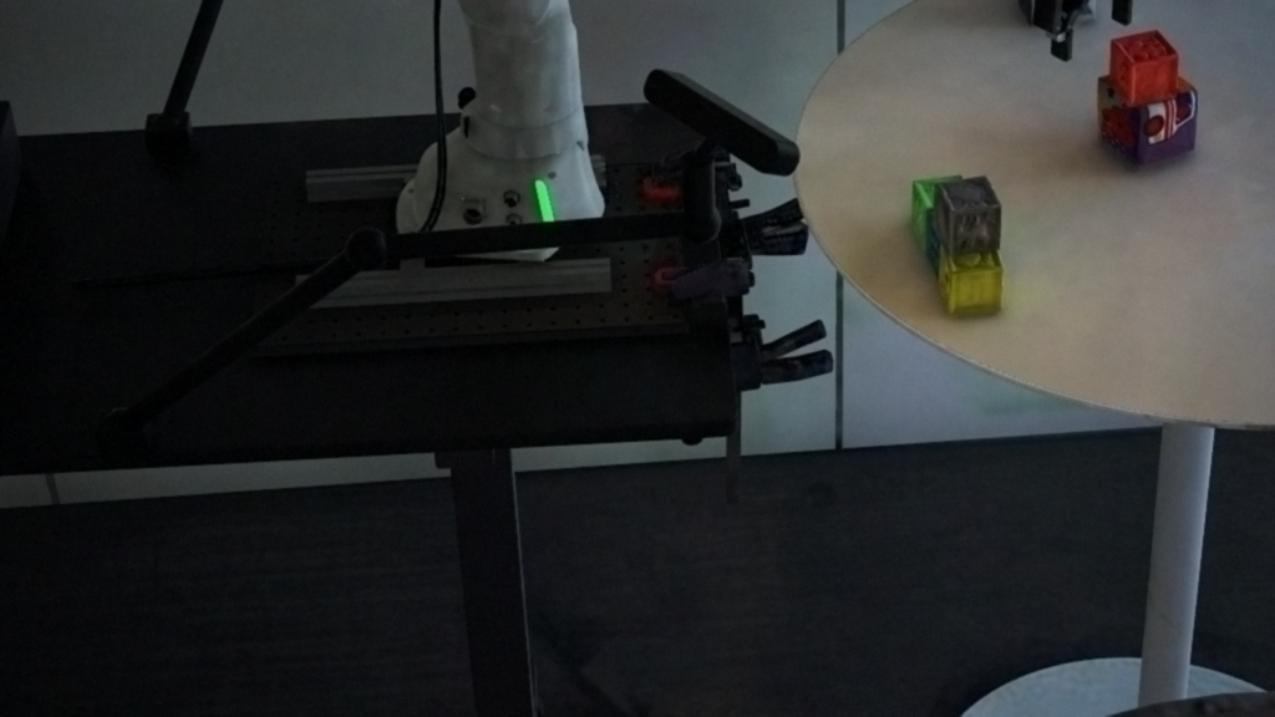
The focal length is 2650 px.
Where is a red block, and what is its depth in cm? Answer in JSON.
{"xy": [1143, 67], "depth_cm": 277.6}
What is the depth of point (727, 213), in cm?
296.8
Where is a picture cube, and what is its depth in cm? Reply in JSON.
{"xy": [1129, 132], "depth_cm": 282.7}
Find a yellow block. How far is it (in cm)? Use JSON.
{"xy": [964, 294], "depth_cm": 264.4}
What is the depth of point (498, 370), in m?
2.727
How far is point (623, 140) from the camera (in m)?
3.061
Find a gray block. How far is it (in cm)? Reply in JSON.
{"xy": [968, 208], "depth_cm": 261.3}
